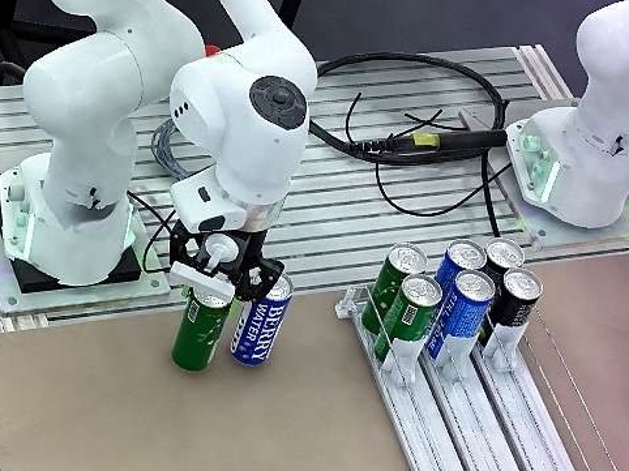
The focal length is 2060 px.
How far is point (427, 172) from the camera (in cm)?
313.2
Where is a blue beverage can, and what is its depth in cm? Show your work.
Location: (478, 288)
Edge pixels: (451, 335), (481, 271)
Size in pixels = sqrt((481 - 451)**2 + (335 - 271)**2) = 71 px
Actual size ~ 9.0 cm
Distance from the camera = focal length * actual size / size in pixels = 2060 * 9.0 / 71 = 261.1 cm
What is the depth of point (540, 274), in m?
2.831
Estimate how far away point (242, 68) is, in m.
2.325
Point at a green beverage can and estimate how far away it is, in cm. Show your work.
Location: (192, 356)
Edge pixels: (179, 325), (218, 338)
Size in pixels = sqrt((218 - 179)**2 + (338 - 325)**2) = 41 px
Actual size ~ 5.2 cm
Distance from the camera = focal length * actual size / size in pixels = 2060 * 5.2 / 41 = 261.3 cm
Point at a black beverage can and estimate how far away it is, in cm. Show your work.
Location: (510, 309)
Edge pixels: (502, 324), (528, 271)
Size in pixels = sqrt((528 - 502)**2 + (324 - 271)**2) = 59 px
Actual size ~ 7.6 cm
Distance from the camera = focal length * actual size / size in pixels = 2060 * 7.6 / 59 = 265.4 cm
